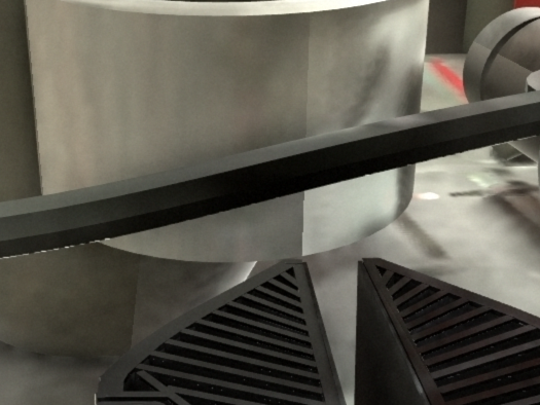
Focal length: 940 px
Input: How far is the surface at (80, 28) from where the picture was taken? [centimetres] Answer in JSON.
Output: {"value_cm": 9.9}
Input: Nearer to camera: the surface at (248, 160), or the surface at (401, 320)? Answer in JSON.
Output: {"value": "surface at (248, 160)"}
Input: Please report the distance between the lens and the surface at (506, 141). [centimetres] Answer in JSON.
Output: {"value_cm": 10.1}
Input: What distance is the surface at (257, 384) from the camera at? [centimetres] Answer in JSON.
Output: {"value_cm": 9.8}
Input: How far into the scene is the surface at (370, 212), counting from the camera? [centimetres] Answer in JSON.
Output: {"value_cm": 11.0}
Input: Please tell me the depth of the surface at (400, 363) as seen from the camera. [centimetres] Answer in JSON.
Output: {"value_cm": 10.5}
